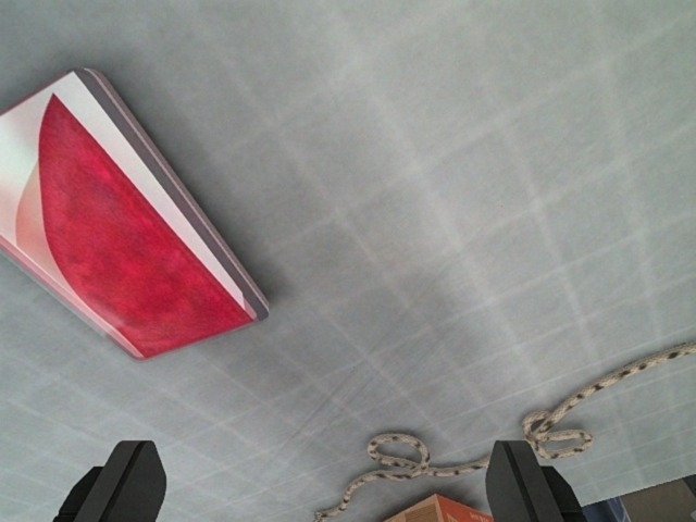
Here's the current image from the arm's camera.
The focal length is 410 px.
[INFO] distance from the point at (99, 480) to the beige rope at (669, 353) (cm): 31.2
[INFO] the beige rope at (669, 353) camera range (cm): 26.2
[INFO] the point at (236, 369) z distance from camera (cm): 24.5
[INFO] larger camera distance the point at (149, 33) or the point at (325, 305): point at (325, 305)
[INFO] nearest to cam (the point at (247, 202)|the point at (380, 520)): point at (247, 202)
